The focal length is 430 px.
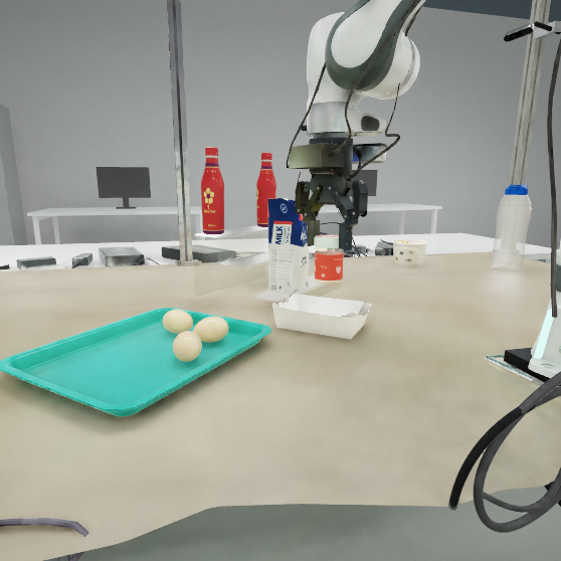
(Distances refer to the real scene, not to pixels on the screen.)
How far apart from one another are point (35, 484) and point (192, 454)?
5.47 inches

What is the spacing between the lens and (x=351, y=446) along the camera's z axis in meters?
0.437

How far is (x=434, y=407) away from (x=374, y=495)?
0.184 m

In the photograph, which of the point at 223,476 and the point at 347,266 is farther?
the point at 347,266

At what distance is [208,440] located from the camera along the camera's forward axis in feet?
1.462

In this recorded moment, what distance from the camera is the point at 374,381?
585mm

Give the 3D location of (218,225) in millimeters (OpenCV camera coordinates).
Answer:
(-138, -121, 964)

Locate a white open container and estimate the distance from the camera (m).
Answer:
[352,326], 0.733 m

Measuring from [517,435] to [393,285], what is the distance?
2.326 ft

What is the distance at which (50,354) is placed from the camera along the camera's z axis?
0.637 metres

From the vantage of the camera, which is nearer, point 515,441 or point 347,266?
point 515,441

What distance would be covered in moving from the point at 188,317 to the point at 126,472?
1.191 feet

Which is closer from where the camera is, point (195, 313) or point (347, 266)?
point (195, 313)

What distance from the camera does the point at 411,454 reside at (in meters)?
0.425

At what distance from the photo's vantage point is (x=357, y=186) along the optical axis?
0.719 m

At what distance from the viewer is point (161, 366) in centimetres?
61.8

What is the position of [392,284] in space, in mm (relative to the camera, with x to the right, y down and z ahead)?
(300, 10, 1162)

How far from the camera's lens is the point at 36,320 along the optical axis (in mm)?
840
